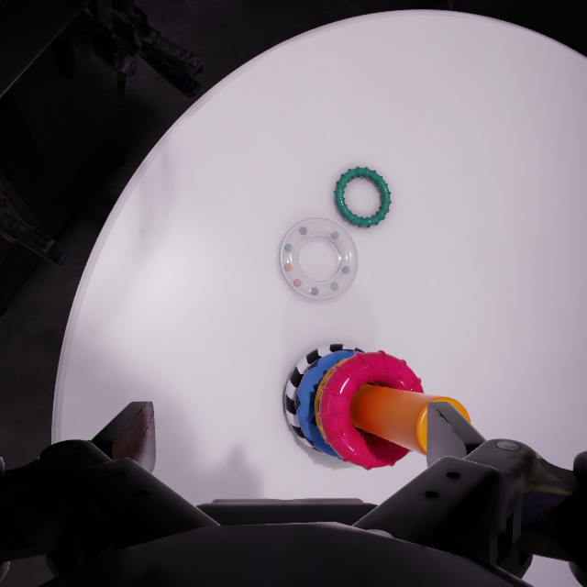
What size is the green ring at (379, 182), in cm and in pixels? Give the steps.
Real size ≈ 6.0 cm
Edge pixels: (345, 173), (379, 221)
Size in the image = √((379 - 345)² + (221 - 173)²) = 59 px
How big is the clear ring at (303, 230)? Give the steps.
Real size ≈ 8.2 cm
Edge pixels: (318, 216), (318, 301)
Size in the image = 301 - 216 = 85 px
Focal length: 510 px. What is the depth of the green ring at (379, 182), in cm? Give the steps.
Distance from the camera = focal length × real size / size in the image = 510 × 6.0 / 59 = 51.9 cm
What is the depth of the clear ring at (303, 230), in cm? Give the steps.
Distance from the camera = focal length × real size / size in the image = 510 × 8.2 / 85 = 49.2 cm
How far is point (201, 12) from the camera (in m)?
1.623
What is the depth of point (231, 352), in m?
0.481
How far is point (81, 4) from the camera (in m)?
0.452
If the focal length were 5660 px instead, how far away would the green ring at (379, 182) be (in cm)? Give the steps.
Distance from the camera = focal length × real size / size in the image = 5660 × 6.0 / 59 = 575.6 cm
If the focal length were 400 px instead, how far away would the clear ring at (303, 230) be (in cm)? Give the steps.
Distance from the camera = focal length × real size / size in the image = 400 × 8.2 / 85 = 38.6 cm
